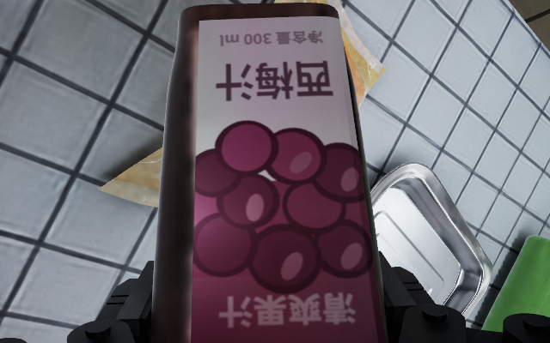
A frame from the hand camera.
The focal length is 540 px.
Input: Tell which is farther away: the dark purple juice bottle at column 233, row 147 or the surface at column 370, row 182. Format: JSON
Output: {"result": "surface at column 370, row 182"}
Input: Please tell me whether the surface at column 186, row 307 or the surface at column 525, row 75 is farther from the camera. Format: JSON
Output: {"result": "surface at column 525, row 75"}
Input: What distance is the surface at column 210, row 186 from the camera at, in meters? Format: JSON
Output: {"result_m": 0.128}
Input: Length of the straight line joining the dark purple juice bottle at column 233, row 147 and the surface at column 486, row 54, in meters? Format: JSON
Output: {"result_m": 0.324}
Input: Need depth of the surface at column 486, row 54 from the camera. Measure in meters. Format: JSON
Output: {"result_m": 0.398}
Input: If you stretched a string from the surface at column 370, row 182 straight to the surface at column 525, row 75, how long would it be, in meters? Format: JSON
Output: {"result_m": 0.169}
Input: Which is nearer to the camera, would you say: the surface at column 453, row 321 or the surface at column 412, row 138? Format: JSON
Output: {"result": "surface at column 453, row 321"}
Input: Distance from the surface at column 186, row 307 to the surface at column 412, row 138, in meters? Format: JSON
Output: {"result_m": 0.296}
